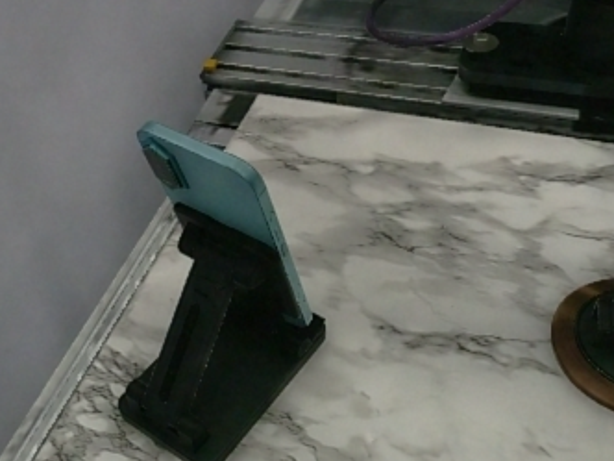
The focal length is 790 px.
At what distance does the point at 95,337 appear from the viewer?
1.645 ft

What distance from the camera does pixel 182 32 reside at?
2.045 feet

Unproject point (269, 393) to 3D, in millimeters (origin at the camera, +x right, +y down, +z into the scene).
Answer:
(-21, 89, 429)

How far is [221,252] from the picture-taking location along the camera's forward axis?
39.1 cm

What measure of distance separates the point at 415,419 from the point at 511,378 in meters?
0.059

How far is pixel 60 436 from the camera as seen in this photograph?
42.5 centimetres

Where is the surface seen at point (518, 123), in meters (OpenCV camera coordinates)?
(0.158, -0.081, 0.616)

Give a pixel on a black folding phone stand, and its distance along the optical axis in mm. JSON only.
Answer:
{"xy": [211, 343], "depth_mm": 397}

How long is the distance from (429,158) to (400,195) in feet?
0.147

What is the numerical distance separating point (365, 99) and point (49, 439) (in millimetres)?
363

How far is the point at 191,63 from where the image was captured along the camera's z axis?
2.137 feet

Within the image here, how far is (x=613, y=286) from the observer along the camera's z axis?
18.67 inches

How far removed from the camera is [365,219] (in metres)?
0.535

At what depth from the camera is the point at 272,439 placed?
420mm

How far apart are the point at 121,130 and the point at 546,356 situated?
0.316m

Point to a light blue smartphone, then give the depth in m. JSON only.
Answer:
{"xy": [215, 191], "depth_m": 0.362}
